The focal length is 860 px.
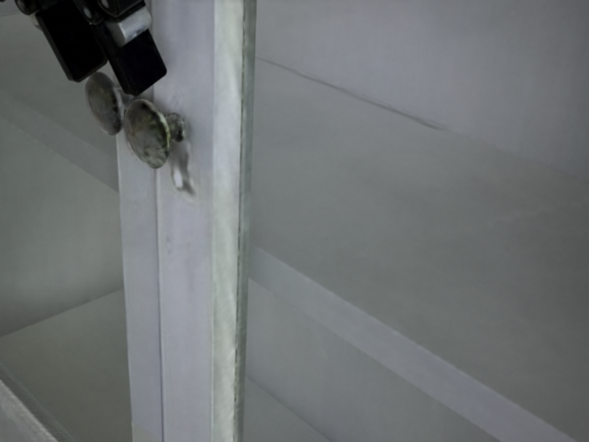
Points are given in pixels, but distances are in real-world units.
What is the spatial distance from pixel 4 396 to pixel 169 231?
438 millimetres

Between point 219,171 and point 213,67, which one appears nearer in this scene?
point 213,67

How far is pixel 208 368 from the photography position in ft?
1.655

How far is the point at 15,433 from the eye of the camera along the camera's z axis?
33.25 inches

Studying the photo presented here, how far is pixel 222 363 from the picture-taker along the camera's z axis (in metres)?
0.505

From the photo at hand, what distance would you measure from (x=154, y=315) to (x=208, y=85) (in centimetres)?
18.8

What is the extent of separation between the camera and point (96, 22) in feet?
1.183

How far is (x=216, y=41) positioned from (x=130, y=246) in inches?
7.28

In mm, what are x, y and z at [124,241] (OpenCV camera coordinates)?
(-110, 13, 552)

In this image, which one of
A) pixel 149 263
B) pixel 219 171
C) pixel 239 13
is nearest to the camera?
pixel 239 13

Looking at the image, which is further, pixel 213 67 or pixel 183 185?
pixel 183 185

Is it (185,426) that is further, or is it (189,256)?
(185,426)

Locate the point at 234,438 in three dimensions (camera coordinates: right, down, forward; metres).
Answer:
(-0.038, 0.138, 0.543)

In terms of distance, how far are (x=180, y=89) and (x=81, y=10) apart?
0.088 m

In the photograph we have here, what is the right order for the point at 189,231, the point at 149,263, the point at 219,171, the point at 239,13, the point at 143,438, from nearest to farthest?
the point at 239,13 → the point at 219,171 → the point at 189,231 → the point at 149,263 → the point at 143,438

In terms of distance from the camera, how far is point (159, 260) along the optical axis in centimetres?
50.9

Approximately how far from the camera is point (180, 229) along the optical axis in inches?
18.96

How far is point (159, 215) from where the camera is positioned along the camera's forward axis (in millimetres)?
493

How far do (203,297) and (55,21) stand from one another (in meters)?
0.170

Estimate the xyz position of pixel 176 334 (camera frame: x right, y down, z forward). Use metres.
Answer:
(-0.072, 0.069, 0.521)

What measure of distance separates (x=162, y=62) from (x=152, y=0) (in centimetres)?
5.9

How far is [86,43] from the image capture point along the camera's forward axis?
1.376 feet

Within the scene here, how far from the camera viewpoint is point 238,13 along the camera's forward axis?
411 mm
